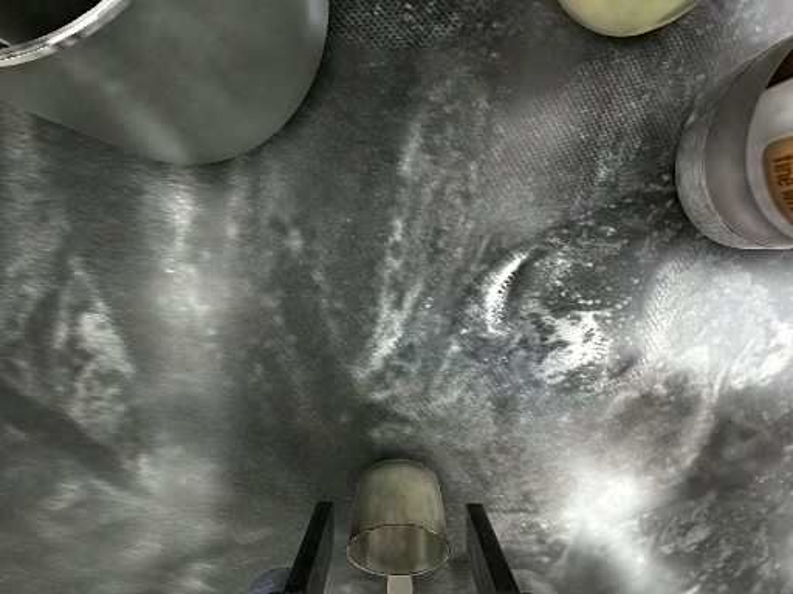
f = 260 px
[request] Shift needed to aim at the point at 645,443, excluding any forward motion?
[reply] To aim the arm at the point at 645,443, jog it 124 mm to the right and 25 mm up.
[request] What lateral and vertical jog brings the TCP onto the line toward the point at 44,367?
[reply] Depth aside, aligning with the point at 44,367 needs a move of 170 mm to the left and 65 mm up.
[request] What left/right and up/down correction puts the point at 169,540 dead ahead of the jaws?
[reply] In its own frame, the gripper should go toward the point at 169,540 by 125 mm to the left and 33 mm down.
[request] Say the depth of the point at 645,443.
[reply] From the viewpoint of this photo, the point at 645,443 is 132 mm away.
